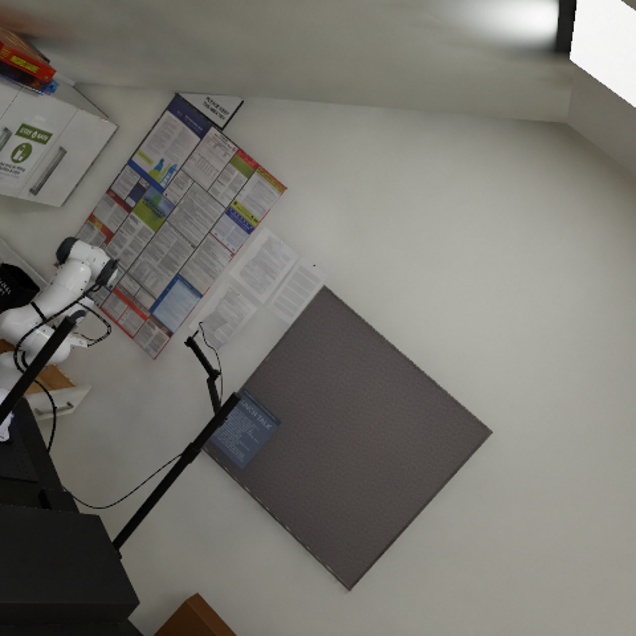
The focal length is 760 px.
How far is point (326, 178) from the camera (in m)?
3.18
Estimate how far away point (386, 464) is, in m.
3.12
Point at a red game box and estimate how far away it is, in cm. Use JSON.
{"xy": [27, 57], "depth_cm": 257.3}
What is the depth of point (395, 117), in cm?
310.2
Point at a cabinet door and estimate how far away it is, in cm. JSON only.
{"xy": [58, 186], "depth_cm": 336.8}
